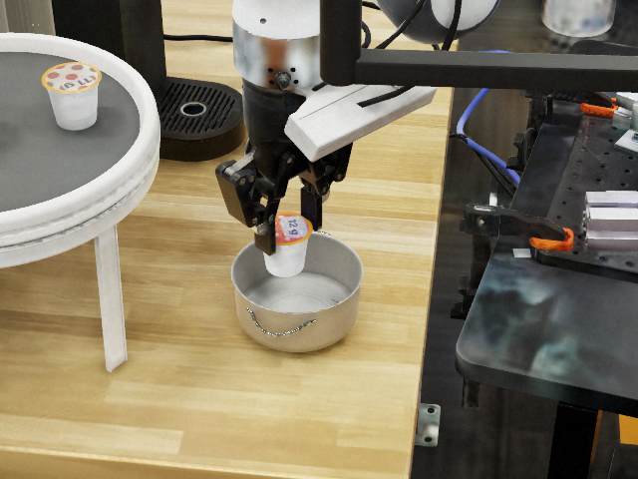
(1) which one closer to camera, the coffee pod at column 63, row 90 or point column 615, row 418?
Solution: The coffee pod at column 63, row 90
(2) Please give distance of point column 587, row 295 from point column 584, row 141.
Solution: Approximately 0.24 m
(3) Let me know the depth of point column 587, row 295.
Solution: Approximately 1.35 m
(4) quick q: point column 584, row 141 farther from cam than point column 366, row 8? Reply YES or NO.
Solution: NO
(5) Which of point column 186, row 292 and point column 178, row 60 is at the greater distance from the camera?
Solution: Point column 178, row 60
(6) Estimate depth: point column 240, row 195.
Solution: Approximately 1.20 m
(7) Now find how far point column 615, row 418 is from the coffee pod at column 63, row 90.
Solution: Approximately 1.33 m
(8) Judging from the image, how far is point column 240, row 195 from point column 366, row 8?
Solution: Approximately 0.68 m
